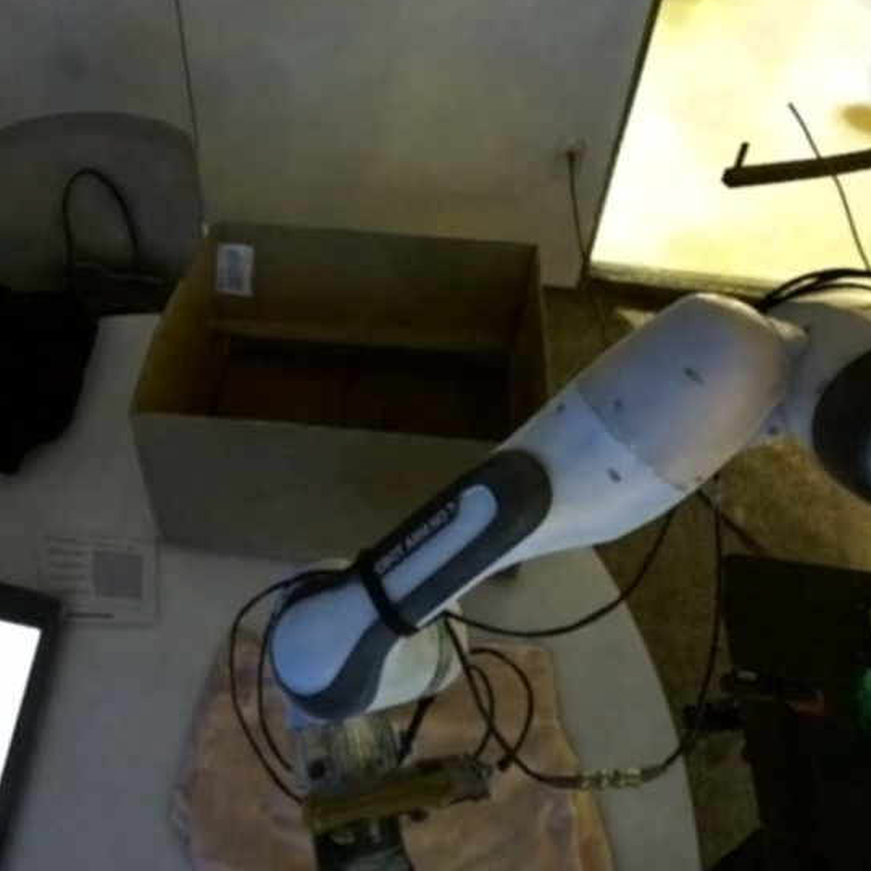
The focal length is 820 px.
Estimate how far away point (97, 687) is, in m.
0.94
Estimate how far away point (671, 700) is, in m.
1.64
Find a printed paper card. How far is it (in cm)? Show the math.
Pixel: (115, 573)
Endpoints: (42, 576), (154, 579)
Size in the image = √((154 - 42)² + (579 - 576)²) = 112 px
Actual size ≈ 14.4 cm
Depth = focal length · actual size / size in the image = 820 · 14.4 / 112 = 105.4 cm
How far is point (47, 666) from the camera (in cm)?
94.4
